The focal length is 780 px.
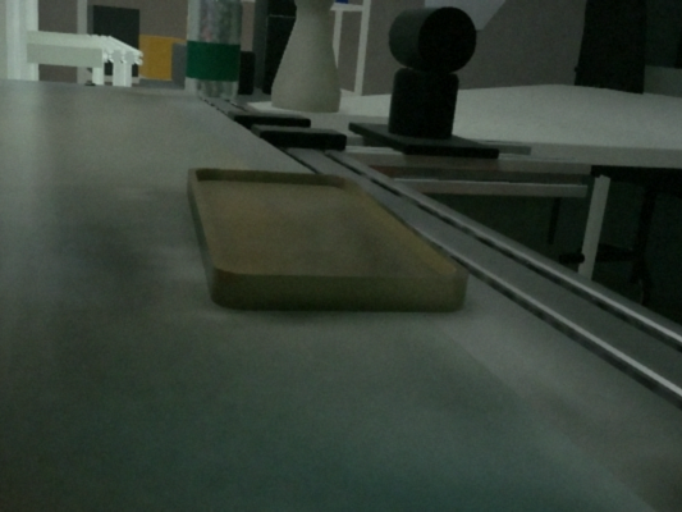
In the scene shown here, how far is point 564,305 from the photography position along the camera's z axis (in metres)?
0.262

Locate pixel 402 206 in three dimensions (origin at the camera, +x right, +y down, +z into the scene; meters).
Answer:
(0.031, -0.025, 0.395)

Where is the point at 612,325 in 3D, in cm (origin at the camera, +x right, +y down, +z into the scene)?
(8.5, 2.2, 24.7)

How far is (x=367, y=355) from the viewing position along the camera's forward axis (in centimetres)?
19.1

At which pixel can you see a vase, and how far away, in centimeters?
(310, 42), 100.0 centimeters

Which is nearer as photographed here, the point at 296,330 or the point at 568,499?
the point at 568,499

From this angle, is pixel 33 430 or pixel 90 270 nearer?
pixel 33 430

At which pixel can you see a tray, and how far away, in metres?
(291, 227), 0.284 metres

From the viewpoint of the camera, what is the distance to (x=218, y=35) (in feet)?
3.316

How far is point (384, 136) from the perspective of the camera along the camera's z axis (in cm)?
61.9

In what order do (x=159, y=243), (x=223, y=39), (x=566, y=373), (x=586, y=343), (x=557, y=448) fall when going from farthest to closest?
(x=223, y=39), (x=159, y=243), (x=586, y=343), (x=566, y=373), (x=557, y=448)

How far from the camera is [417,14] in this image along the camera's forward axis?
0.612 meters

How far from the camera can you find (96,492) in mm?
125

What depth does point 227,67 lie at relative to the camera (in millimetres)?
1028

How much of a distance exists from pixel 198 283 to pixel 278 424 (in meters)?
0.087

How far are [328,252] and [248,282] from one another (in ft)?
0.169

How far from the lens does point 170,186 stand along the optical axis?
36.1cm

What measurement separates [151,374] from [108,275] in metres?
0.070

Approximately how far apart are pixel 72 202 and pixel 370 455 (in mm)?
211
